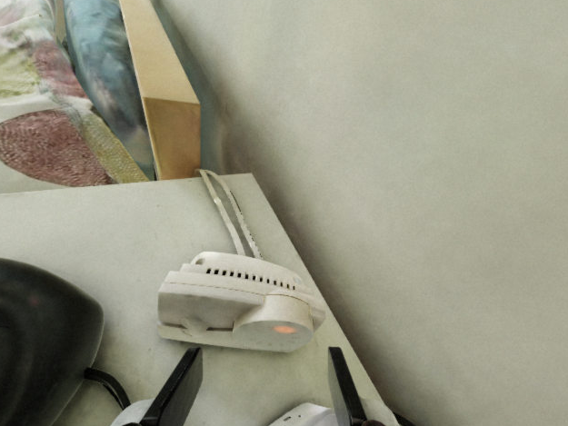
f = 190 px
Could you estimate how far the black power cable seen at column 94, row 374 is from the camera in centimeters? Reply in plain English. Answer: Somewhere near 11.1 cm.
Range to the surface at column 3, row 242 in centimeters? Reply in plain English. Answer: Close to 15.1 cm.
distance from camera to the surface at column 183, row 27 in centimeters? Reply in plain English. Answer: Roughly 66.6 cm.
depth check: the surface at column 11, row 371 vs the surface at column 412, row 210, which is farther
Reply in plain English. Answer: The surface at column 412, row 210, it's more distant.
